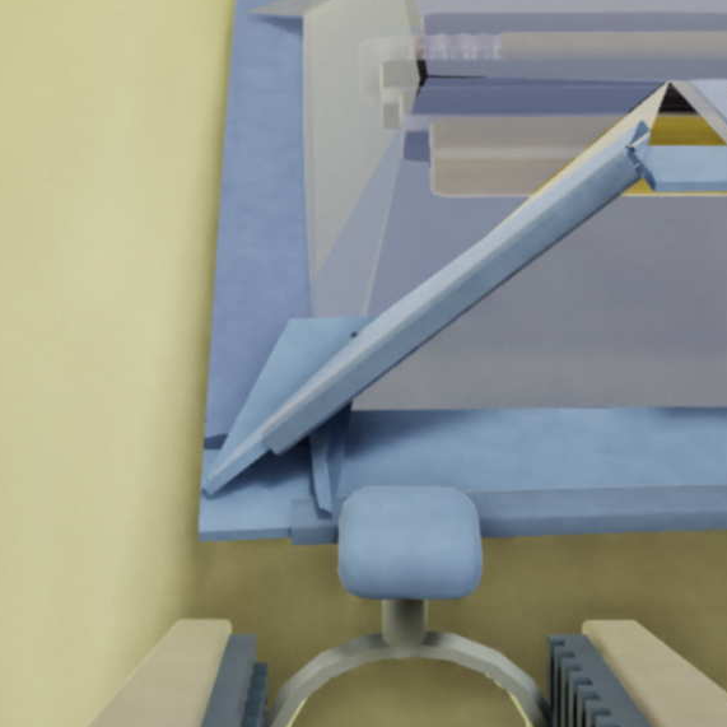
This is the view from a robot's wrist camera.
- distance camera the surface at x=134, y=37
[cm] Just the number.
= 21.7
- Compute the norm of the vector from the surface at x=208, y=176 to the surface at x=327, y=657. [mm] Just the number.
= 91
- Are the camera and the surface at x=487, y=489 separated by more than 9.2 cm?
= Yep
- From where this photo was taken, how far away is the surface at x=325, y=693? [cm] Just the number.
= 16.6
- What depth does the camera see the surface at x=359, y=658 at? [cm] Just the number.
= 12.6
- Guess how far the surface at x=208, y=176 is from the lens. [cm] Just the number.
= 20.4
